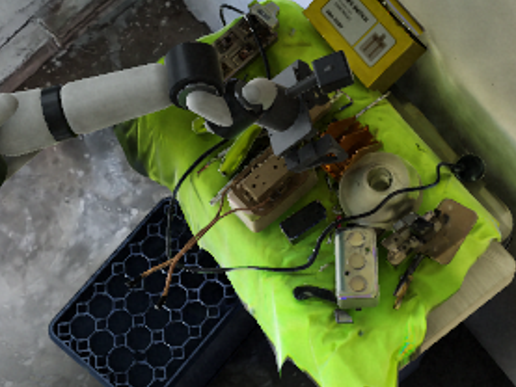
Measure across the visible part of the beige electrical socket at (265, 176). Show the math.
Real size ≈ 6.7 cm
Edges: (252, 162), (285, 198)
Apparent size = sqrt((285 - 252)^2 + (198 - 162)^2) = 49 px
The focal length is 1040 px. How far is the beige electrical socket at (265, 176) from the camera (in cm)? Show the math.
Distance from the camera = focal length * real size / apparent size = 1040 * 6.7 / 49 = 142.2 cm
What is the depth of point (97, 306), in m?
2.315
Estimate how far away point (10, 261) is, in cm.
258.2
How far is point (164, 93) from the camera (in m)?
1.172
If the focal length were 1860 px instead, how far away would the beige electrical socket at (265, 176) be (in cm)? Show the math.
Distance from the camera = focal length * real size / apparent size = 1860 * 6.7 / 49 = 254.3 cm
